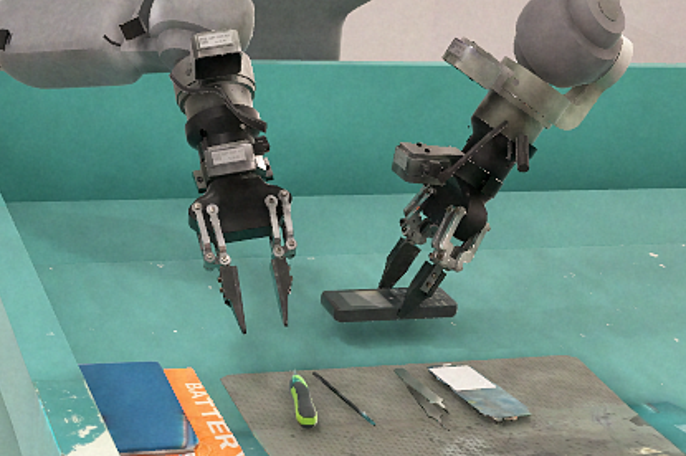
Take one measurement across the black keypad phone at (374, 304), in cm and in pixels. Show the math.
Physical size ~ 12.9 cm
Edges: (322, 306), (455, 301)
Apparent size = sqrt((455 - 322)**2 + (306 - 301)**2) = 133 px
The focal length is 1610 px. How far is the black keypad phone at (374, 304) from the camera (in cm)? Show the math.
Distance from the camera = focal length * physical size / apparent size = 1610 * 12.9 / 133 = 156.2 cm
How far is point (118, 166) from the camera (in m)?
1.85
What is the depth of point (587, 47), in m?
1.45
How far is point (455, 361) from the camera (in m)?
1.52
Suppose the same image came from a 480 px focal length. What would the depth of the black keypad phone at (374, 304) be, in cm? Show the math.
Distance from the camera = focal length * physical size / apparent size = 480 * 12.9 / 133 = 46.6 cm
